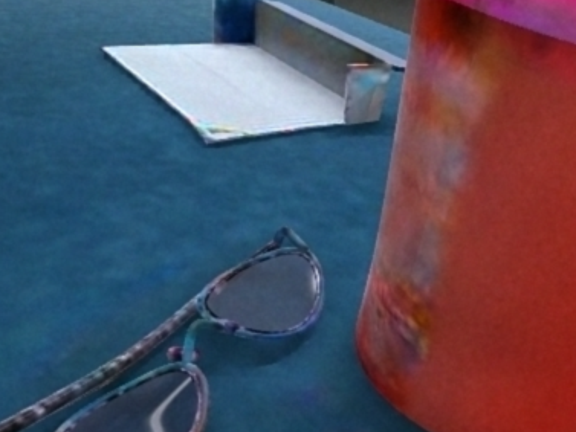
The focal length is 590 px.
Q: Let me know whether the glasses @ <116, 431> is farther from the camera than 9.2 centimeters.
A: yes
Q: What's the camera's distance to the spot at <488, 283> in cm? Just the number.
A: 12.3
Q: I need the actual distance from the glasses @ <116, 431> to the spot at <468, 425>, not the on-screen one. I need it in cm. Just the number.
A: 8.8
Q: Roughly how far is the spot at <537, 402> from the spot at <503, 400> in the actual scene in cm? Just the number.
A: 0.8
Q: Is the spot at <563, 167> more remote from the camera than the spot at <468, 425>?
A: no
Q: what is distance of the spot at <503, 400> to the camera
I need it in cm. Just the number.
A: 13.9
